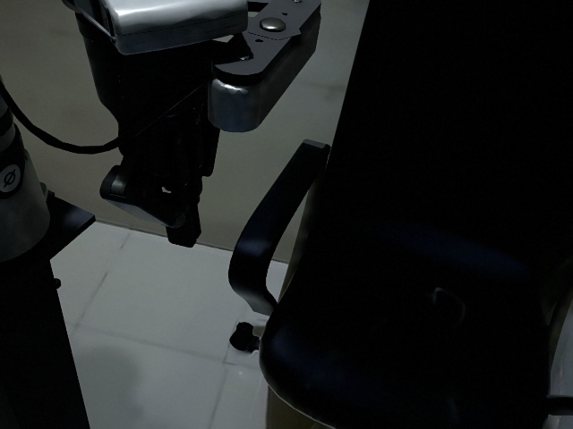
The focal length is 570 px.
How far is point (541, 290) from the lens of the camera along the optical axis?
1055mm

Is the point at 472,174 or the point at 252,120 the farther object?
the point at 472,174

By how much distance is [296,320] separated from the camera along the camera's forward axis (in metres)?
1.05

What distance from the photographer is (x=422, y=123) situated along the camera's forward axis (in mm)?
1080

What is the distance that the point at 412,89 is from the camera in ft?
3.53

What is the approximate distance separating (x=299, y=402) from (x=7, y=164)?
595 millimetres

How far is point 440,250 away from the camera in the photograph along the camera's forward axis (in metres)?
1.09

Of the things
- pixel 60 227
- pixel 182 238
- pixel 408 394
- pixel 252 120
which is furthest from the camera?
pixel 408 394

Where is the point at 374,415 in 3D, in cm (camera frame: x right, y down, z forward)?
(14.3, 32.6, 93.0)

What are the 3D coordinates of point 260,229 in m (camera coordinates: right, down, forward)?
(-0.042, 0.023, 0.910)

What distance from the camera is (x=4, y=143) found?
0.64 meters

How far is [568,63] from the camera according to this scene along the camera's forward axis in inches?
39.69

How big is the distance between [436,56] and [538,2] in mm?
192

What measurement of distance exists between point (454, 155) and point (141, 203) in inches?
32.92

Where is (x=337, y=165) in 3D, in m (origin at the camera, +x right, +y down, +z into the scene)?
(0.100, -0.095, 1.112)

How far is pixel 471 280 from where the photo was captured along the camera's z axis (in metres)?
1.09

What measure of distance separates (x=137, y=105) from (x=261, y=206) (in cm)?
61.4

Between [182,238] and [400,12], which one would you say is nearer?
[182,238]

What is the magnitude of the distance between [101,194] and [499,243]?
877mm

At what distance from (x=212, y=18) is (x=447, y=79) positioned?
2.893 feet

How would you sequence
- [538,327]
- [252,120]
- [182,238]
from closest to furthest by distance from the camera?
[252,120] → [182,238] → [538,327]

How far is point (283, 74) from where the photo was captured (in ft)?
1.01
